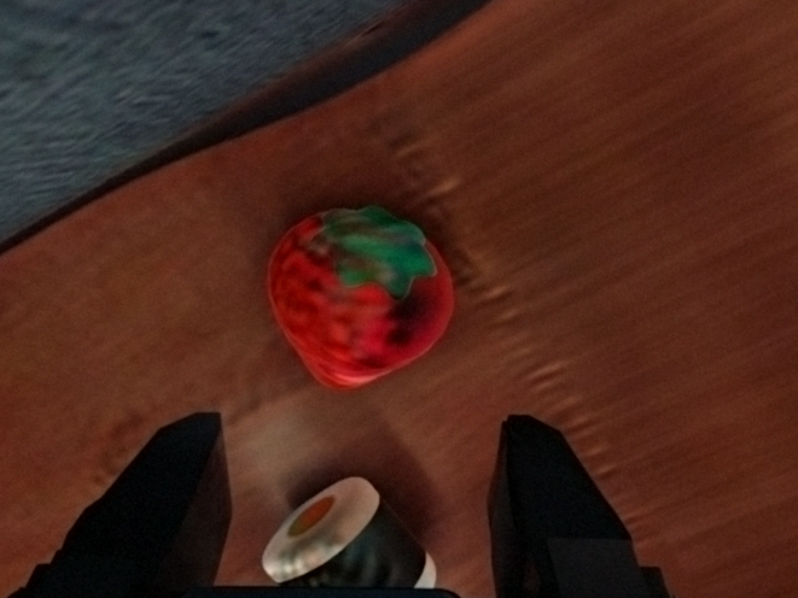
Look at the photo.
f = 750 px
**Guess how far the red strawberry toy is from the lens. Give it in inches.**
6.4 inches.

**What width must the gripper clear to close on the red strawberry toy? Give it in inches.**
1.6 inches.

